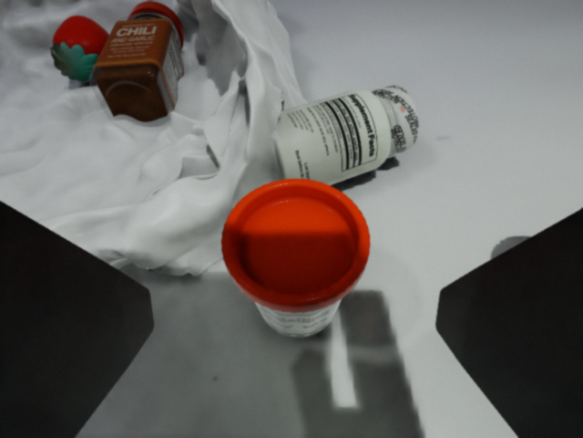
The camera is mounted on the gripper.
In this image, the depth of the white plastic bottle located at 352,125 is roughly 16.6 centimetres.
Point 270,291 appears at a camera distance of 10.1 centimetres.
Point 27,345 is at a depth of 4.8 centimetres.
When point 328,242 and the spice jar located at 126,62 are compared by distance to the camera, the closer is point 328,242.
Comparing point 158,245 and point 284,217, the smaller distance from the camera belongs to point 284,217.
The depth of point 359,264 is 10.5 centimetres.
